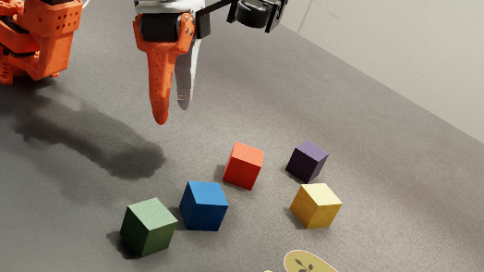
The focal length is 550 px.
The yellow cube at 320,208 is approximately 41 mm in width.
The green cube at 151,236 measures 48 mm across.
The distance of the purple cube at 308,164 from the blue cube at 210,209 is about 158 mm.
